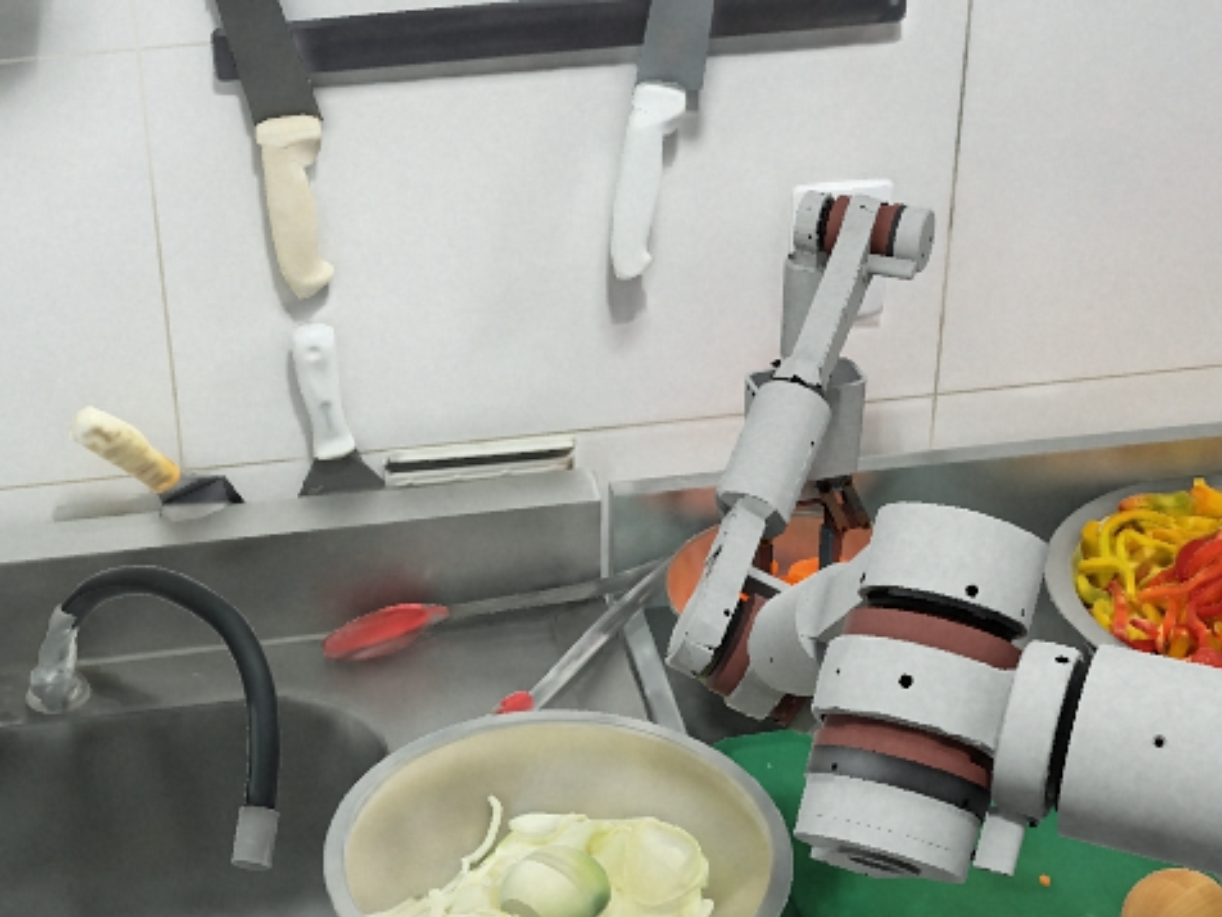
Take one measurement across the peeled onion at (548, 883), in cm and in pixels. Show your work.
Actual span ≈ 6.6 cm
Edge pixels: (515, 865), (602, 914)
Span in pixels = √((602 − 515)² + (914 − 865)²) = 100 px
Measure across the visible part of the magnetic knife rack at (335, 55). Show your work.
Actual span ≈ 25.9 cm
Edge pixels: (295, 48), (646, 17)
Span in pixels = √((646 − 295)² + (48 − 17)²) = 352 px
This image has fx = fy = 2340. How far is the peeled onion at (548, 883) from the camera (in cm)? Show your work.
Distance = focal length × actual span / span in pixels = 2340 × 6.6 / 100 = 154.4 cm
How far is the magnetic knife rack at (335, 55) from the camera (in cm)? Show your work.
Distance = focal length × actual span / span in pixels = 2340 × 25.9 / 352 = 172.2 cm
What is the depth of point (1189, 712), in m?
1.05
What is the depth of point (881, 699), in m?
1.10
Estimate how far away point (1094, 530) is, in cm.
191.3
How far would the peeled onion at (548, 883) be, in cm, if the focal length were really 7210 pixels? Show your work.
Distance = focal length × actual span / span in pixels = 7210 × 6.6 / 100 = 475.9 cm
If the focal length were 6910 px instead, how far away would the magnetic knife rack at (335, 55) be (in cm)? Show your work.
Distance = focal length × actual span / span in pixels = 6910 × 25.9 / 352 = 508.4 cm
